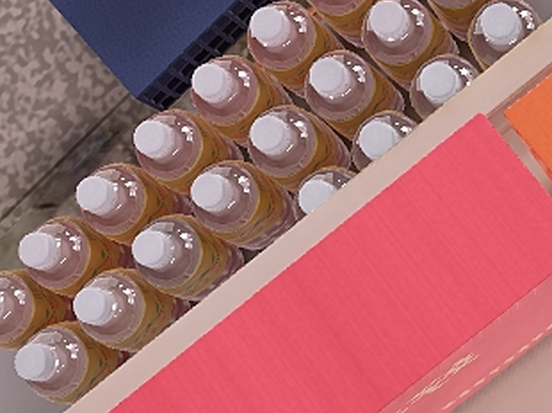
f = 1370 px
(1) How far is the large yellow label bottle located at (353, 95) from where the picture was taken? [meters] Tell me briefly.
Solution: 1.3 meters from the camera.
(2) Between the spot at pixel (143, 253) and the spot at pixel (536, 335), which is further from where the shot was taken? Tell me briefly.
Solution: The spot at pixel (143, 253) is more distant.
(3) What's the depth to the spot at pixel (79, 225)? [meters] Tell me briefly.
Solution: It's about 1.4 meters away.
